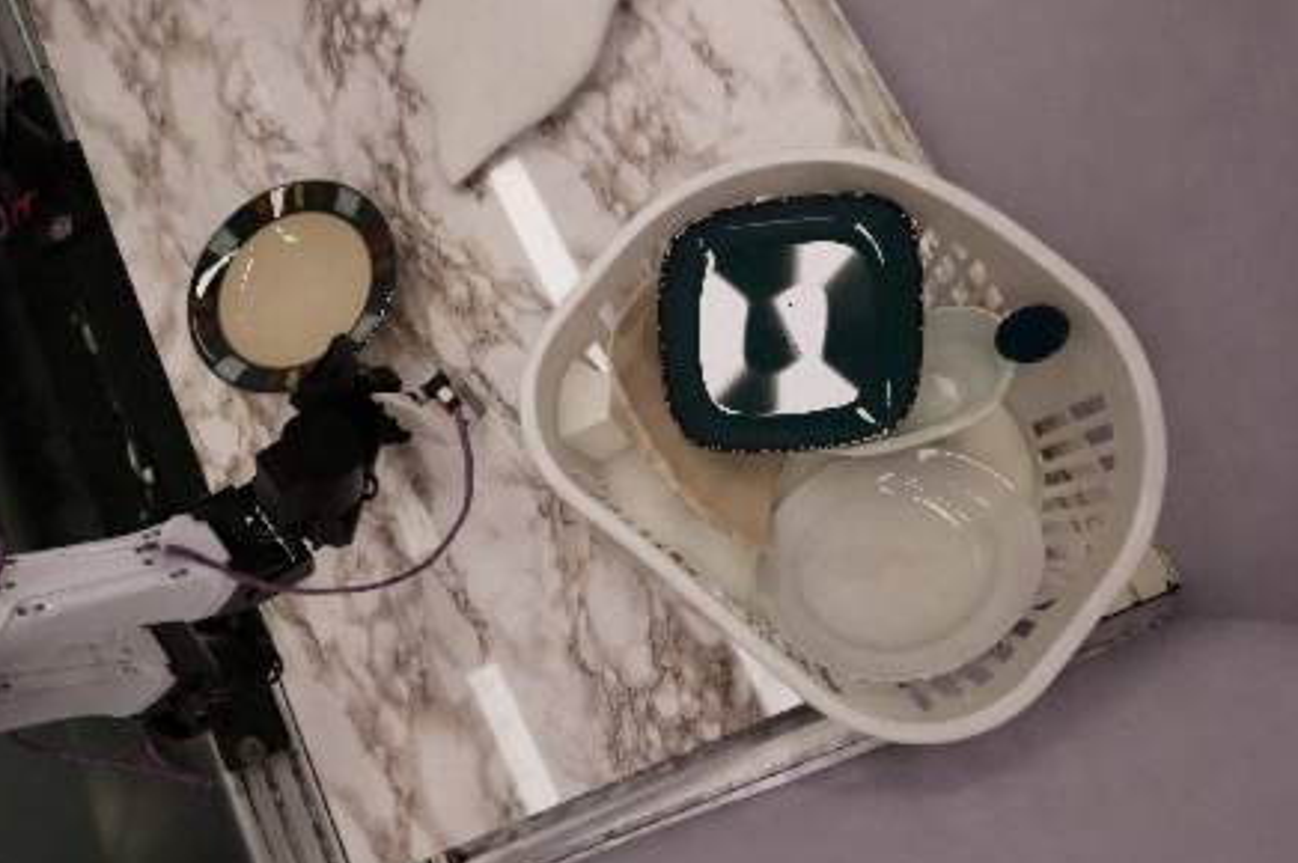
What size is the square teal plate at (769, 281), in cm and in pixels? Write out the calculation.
Actual span ≈ 19.0 cm
Opposite edges: (658, 322), (922, 322)
Span in pixels = 922 − 658 = 264 px
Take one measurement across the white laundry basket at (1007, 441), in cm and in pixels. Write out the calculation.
Actual span ≈ 41.2 cm
Opposite edges: (626, 223), (1101, 618)
Span in pixels = √((1101 − 626)² + (618 − 223)²) = 618 px
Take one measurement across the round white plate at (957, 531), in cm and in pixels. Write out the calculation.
Actual span ≈ 20.8 cm
Opposite edges: (805, 657), (994, 469)
Span in pixels = √((994 − 805)² + (657 − 469)²) = 267 px
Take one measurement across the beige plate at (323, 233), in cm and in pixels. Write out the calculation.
Actual span ≈ 21.9 cm
Opposite edges: (190, 338), (389, 230)
Span in pixels = √((389 − 190)² + (338 − 230)²) = 226 px
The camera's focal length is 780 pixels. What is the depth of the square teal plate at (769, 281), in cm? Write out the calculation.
Distance = focal length × actual span / span in pixels = 780 × 19.0 / 264 = 56.1 cm
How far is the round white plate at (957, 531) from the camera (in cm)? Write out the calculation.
Distance = focal length × actual span / span in pixels = 780 × 20.8 / 267 = 60.8 cm
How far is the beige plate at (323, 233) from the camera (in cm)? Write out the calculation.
Distance = focal length × actual span / span in pixels = 780 × 21.9 / 226 = 75.6 cm
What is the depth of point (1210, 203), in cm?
43.6
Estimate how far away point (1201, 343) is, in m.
0.49
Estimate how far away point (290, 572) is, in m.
0.59
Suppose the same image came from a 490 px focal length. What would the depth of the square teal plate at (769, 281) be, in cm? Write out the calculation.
Distance = focal length × actual span / span in pixels = 490 × 19.0 / 264 = 35.3 cm
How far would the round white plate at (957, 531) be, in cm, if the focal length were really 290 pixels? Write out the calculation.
Distance = focal length × actual span / span in pixels = 290 × 20.8 / 267 = 22.6 cm
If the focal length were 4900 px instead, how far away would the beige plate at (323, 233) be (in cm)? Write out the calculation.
Distance = focal length × actual span / span in pixels = 4900 × 21.9 / 226 = 474.8 cm
